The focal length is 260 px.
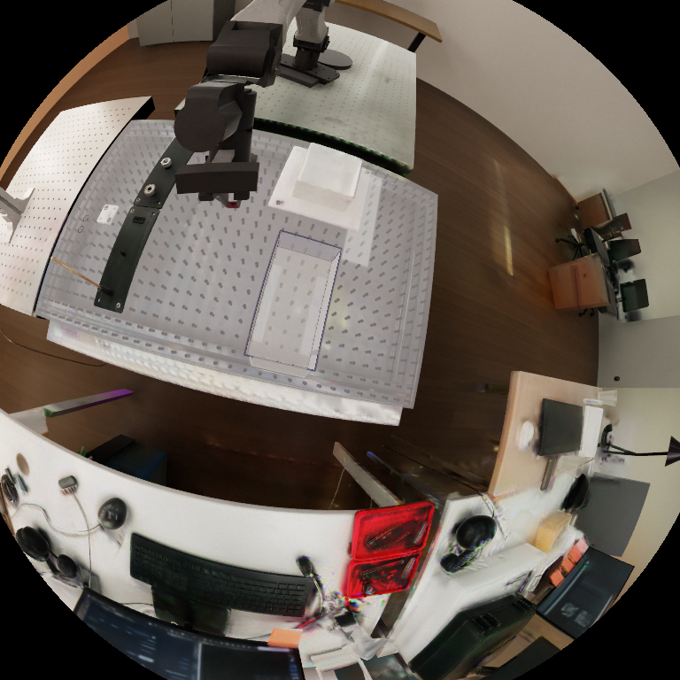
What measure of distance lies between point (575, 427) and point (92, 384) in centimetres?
214.7

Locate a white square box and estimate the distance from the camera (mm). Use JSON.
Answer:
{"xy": [329, 172], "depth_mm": 458}

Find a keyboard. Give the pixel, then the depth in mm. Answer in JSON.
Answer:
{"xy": [175, 571], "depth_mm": 339}

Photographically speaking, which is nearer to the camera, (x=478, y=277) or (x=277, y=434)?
(x=277, y=434)

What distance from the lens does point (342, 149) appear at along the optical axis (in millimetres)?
496

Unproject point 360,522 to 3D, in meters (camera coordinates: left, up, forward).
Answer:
(-0.045, -0.396, 0.473)

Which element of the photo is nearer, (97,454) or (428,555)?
(428,555)

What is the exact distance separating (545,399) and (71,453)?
1.27 metres

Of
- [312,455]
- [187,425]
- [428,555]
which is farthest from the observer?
[312,455]

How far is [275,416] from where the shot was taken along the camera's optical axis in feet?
3.71

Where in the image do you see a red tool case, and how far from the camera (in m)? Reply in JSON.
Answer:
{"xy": [396, 560], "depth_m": 0.492}

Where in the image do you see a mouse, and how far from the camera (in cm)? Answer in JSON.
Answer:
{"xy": [114, 506], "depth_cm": 31.0}

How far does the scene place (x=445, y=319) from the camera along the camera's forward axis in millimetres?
1442

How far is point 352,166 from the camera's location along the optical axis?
1.471 ft

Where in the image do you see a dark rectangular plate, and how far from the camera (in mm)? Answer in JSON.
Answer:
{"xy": [143, 225], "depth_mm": 347}

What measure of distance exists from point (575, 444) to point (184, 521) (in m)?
1.32

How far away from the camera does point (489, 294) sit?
158.0cm

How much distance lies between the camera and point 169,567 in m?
0.34

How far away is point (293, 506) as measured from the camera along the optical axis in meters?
1.11

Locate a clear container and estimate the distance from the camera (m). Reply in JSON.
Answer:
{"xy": [283, 325], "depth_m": 0.415}

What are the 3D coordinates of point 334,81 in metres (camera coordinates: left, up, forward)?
(0.016, 0.718, 0.479)

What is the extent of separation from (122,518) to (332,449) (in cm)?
98.4

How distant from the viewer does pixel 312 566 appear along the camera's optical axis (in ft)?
1.46
